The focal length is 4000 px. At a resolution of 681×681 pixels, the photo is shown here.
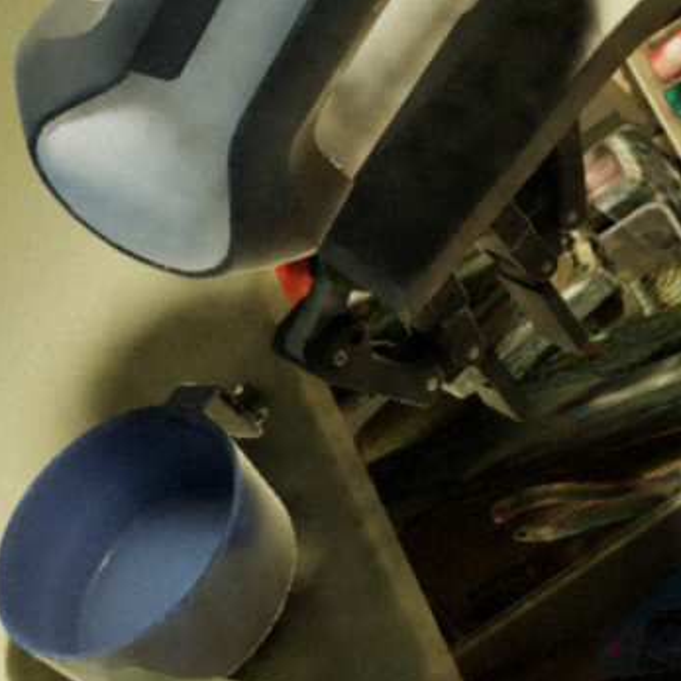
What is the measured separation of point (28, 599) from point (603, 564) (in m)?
0.250

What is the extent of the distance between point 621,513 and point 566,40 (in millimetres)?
431

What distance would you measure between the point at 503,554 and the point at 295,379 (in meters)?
0.205

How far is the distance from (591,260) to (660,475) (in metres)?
0.095

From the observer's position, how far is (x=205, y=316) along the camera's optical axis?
61.93 inches

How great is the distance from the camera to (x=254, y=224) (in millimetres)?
1075

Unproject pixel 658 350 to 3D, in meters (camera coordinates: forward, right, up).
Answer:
(1.693, 0.135, -0.004)

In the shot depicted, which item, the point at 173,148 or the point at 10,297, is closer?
the point at 173,148

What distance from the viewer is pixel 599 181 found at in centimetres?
169.7

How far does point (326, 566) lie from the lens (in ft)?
4.790

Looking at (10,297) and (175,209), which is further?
(10,297)

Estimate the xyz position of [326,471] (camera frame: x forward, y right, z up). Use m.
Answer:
(1.487, -0.005, -0.049)

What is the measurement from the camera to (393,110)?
1109mm

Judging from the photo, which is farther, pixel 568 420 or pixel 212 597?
pixel 568 420

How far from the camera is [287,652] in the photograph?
4.745 ft

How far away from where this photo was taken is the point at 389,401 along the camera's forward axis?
5.623ft

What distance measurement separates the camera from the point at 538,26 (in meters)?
1.210

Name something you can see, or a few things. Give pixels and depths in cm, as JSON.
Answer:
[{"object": "blue bowl", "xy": [93, 593], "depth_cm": 151.2}]
